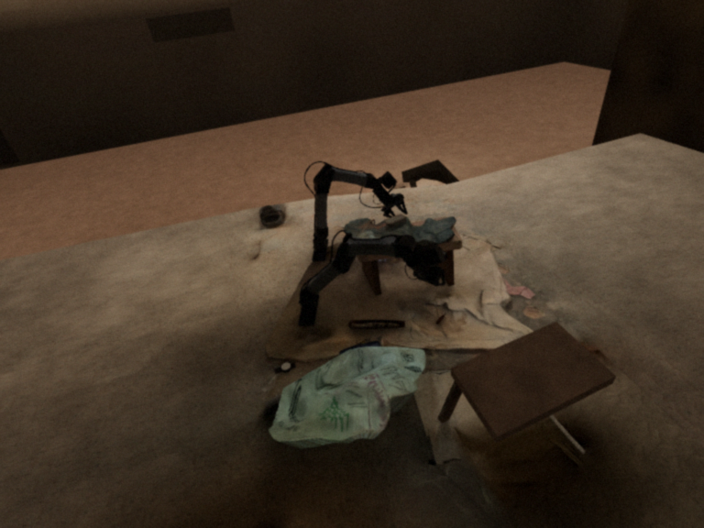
What's the distance from my viewpoint to the light green sack located at [346, 387]?
(a) 1.25m (b) 0.65m (c) 2.42m
a
For the log: distance between the light green sack located at [346, 387] and the dark brown stick located at [374, 324]?
(a) 0.39m (b) 0.19m
a
The point at [490, 517] and the point at [641, 496]: distance?
(a) 0.80m (b) 0.40m (c) 1.60m (d) 3.22m
b
What's the depth of the dark brown stick located at [374, 324] in this frame?
(a) 1.60m (b) 2.26m
a
